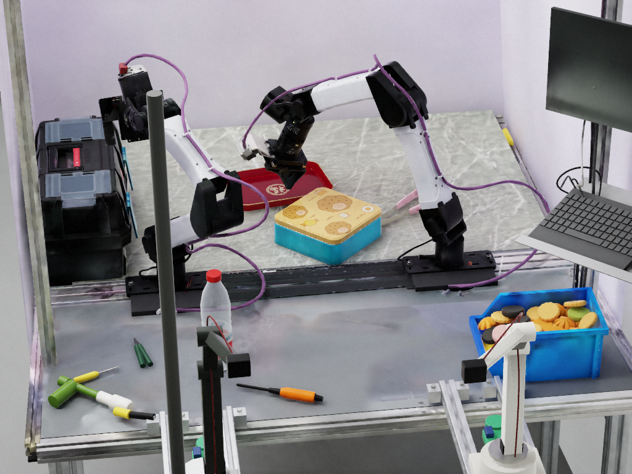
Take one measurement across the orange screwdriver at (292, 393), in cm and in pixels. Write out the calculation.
Physical size ≈ 18.0 cm
Endpoints: (236, 384), (323, 399)
Size in pixels = √((323 − 236)² + (399 − 384)²) = 88 px
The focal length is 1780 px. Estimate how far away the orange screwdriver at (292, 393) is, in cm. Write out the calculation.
Depth = focal length × physical size / size in pixels = 1780 × 18.0 / 88 = 364.1 cm
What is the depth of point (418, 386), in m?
3.550
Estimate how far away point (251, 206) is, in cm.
413.9
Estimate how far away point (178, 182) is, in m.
4.275
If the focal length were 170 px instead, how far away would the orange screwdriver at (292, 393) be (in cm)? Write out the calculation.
Depth = focal length × physical size / size in pixels = 170 × 18.0 / 88 = 34.8 cm
